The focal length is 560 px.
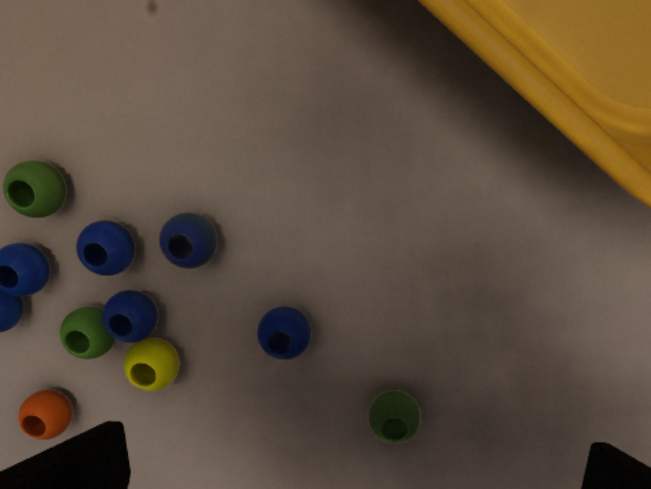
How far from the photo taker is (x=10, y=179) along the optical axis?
0.185 metres

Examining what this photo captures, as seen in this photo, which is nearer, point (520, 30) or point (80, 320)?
point (520, 30)

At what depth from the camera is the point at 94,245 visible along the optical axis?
19.5 centimetres

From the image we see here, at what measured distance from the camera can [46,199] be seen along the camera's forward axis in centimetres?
18.7

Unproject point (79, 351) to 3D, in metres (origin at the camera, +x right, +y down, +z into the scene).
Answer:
(-0.086, 0.038, 0.202)

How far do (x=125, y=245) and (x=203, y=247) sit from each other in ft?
0.091

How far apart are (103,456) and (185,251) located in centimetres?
9.7

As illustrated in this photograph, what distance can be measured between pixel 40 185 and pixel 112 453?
111mm

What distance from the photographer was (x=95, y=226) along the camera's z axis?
7.48 inches

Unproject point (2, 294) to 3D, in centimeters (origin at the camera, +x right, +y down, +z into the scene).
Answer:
(-11.3, 1.8, 20.3)

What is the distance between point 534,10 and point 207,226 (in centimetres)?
11.9

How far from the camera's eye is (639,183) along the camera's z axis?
0.106 metres

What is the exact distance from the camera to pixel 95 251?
0.196 m

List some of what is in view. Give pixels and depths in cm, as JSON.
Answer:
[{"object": "green bead", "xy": [88, 343], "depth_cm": 20.8}, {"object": "blue bead", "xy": [296, 331], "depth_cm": 18.9}, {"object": "orange bead", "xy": [36, 413], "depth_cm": 21.2}]

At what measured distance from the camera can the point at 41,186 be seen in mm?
186

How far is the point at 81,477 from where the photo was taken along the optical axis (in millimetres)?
94

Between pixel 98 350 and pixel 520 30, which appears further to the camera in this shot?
pixel 98 350
